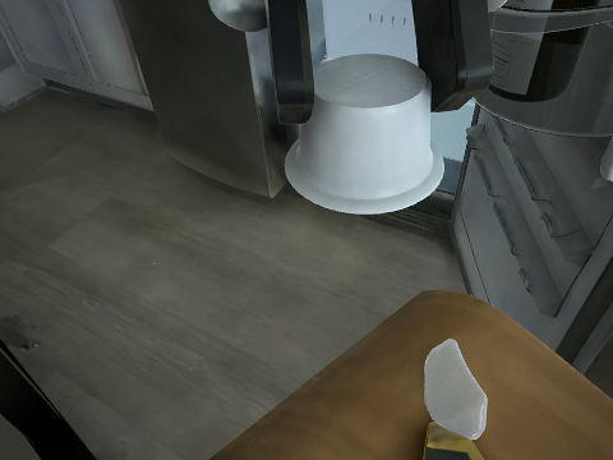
distance camera to the white flared cylinder located at (358, 137) = 9.4 centimeters
the spot at pixel (9, 337) depth from viewpoint = 101.1 centimeters
the spot at pixel (409, 455) depth (from camera) = 24.0 centimeters
farther item, the spot at pixel (418, 32) vs the spot at pixel (55, 290) = the spot at pixel (55, 290)
farthest of the spot at pixel (225, 210) and the spot at pixel (598, 295) = the spot at pixel (225, 210)
camera depth of the spot at pixel (575, 271) = 49.6 centimeters
the white flared cylinder located at (358, 137) to the spot at pixel (598, 295) straight line = 45.6 centimeters
